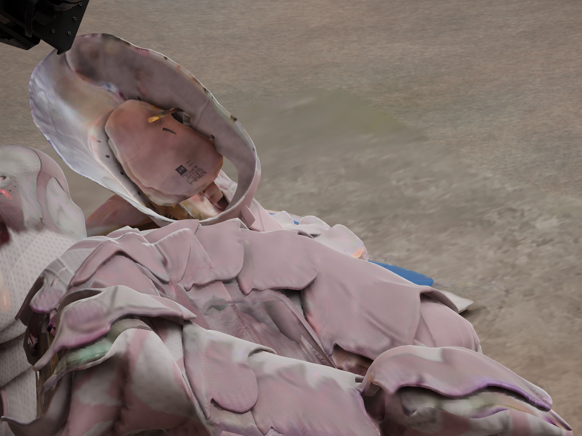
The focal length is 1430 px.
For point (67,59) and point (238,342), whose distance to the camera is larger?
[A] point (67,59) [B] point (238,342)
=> A
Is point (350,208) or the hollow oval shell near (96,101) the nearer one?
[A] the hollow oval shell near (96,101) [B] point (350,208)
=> A
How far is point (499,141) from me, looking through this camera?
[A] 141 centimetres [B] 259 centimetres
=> B
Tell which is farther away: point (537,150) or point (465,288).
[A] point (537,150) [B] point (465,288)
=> A
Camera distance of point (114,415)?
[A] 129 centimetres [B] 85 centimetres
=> B
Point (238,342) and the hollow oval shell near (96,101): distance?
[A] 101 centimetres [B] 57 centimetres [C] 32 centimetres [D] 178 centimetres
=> B
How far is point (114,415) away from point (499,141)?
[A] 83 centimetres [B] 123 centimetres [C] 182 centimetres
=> C
